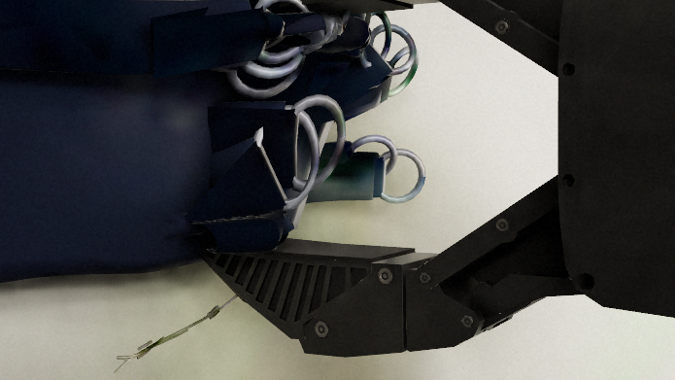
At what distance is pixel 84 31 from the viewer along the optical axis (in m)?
0.213

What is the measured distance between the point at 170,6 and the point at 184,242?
7.4 cm

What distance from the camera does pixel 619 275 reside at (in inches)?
6.96

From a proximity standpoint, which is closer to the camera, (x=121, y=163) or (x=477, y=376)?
(x=121, y=163)

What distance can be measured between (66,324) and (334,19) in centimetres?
12.0

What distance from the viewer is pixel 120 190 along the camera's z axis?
24.0 centimetres

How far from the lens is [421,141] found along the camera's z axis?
355 millimetres

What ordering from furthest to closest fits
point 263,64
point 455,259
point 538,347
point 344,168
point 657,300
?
point 538,347 > point 344,168 > point 263,64 > point 455,259 > point 657,300

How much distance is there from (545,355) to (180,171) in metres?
0.250

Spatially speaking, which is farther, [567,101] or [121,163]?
[121,163]

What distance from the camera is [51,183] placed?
8.88 inches

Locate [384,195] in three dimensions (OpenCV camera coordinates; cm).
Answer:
(1.8, 0.2, 32.5)

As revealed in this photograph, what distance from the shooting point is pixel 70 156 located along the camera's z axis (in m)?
0.227

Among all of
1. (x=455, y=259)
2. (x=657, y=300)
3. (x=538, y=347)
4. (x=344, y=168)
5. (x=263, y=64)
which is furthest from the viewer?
(x=538, y=347)

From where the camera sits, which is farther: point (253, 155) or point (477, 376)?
point (477, 376)

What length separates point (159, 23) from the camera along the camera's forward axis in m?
0.218

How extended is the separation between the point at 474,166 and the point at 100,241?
19.4cm

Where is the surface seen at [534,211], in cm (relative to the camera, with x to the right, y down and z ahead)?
(4.8, 0.5, 20.1)

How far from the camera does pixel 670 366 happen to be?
527 mm

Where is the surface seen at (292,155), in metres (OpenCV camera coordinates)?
(-0.014, -0.011, 0.263)

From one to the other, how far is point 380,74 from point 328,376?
11.9cm

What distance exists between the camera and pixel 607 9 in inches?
6.88

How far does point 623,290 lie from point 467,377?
0.217m
